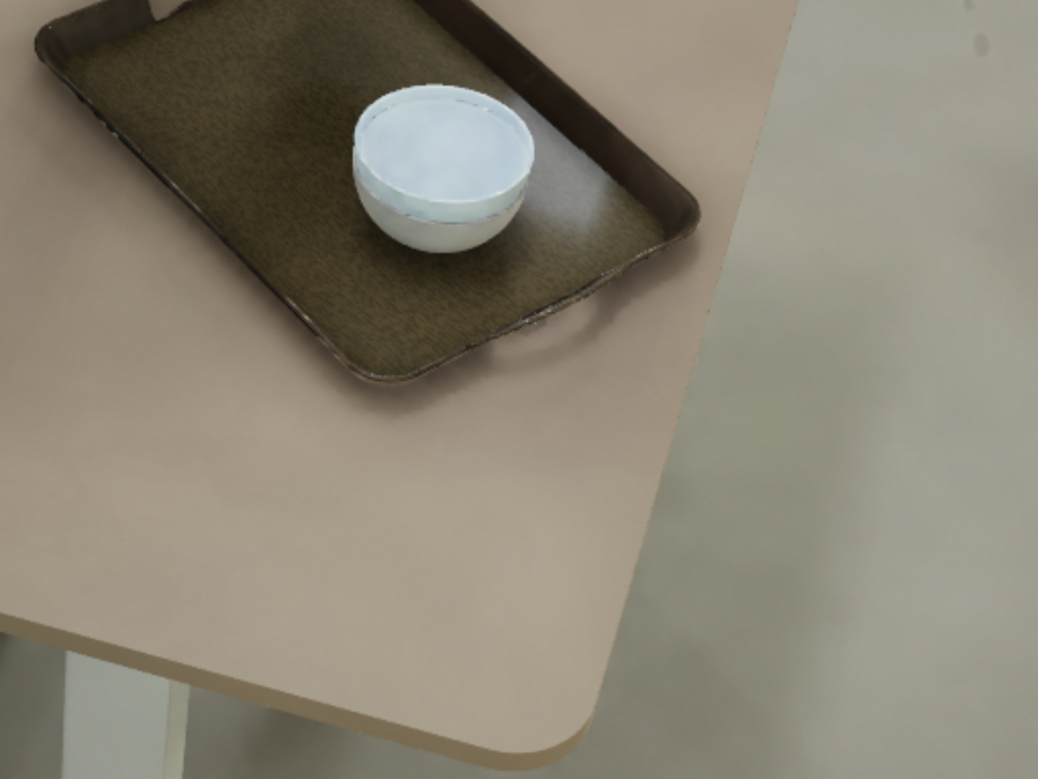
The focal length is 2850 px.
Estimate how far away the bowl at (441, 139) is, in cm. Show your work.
Actual span ≈ 11.5 cm
Edges: (355, 153), (534, 153)
Span in the image = 534 − 355 = 179 px
Depth = focal length × actual span ÷ span in the image = 2850 × 11.5 ÷ 179 = 183.1 cm
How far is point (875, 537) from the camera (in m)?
2.931
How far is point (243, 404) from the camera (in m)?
1.721
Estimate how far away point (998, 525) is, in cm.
296.9
